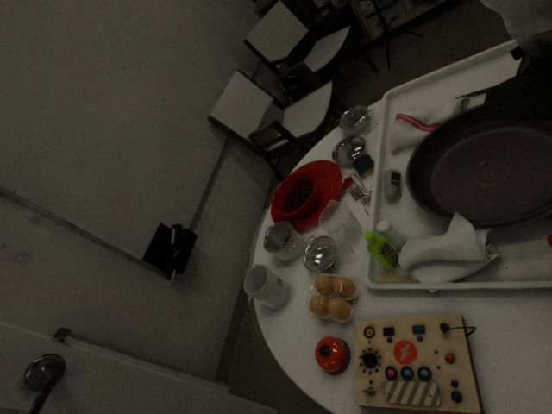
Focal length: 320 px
what is distance of the white cloth at column 422, row 254 to the camera
Give it in m.
Around 0.611 m.
how far the red bowl at column 279, row 208 from the wooden switch board at column 395, row 367
Give it in m.
Around 0.553 m.
In this image, which is closer: pixel column 23, row 42 or the red call bell at column 329, row 358?
The red call bell at column 329, row 358.
What distance separates pixel column 19, row 301 from the camera? Give it in m.
Around 1.113 m.
Please compare the clear measuring cup at column 336, row 216 and the armchair at column 318, row 69 and say which is nearer to the camera.
The clear measuring cup.
